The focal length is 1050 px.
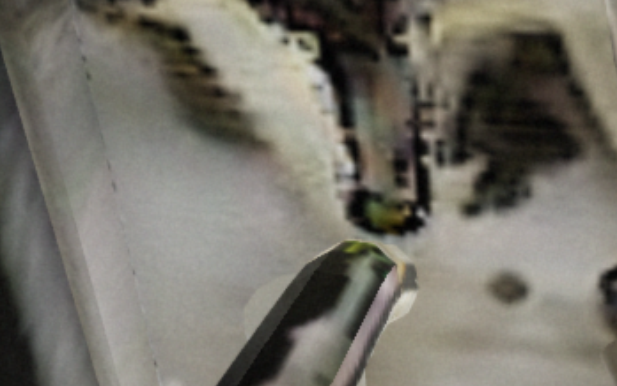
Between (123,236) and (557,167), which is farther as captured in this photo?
(123,236)

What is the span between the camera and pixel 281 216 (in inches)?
4.75

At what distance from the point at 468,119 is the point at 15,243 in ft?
0.16

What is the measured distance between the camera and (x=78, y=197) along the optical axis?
11.6 cm

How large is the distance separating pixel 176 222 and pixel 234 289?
0.01 metres

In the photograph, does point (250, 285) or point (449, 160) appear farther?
point (250, 285)

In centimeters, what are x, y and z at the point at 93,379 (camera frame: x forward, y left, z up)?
(13.4, 2.8, -2.4)

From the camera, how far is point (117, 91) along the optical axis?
11.4cm

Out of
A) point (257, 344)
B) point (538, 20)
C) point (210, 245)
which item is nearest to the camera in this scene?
point (257, 344)

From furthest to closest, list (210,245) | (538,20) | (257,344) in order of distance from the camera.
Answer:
(210,245) → (538,20) → (257,344)

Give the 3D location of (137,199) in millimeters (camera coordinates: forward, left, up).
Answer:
(124, 20, -1)

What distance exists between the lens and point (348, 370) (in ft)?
0.23

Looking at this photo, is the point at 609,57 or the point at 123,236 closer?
the point at 609,57

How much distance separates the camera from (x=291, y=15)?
0.10 metres

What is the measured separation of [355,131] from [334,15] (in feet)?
0.05

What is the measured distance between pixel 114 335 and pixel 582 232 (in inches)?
2.29

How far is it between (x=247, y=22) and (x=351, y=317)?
0.04 metres

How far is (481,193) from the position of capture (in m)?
0.11

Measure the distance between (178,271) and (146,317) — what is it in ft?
0.04

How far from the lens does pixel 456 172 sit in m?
0.11

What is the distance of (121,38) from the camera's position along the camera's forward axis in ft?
0.36

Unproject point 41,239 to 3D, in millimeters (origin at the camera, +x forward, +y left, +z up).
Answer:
(116, 30, -5)

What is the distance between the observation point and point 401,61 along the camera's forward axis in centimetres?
10.3
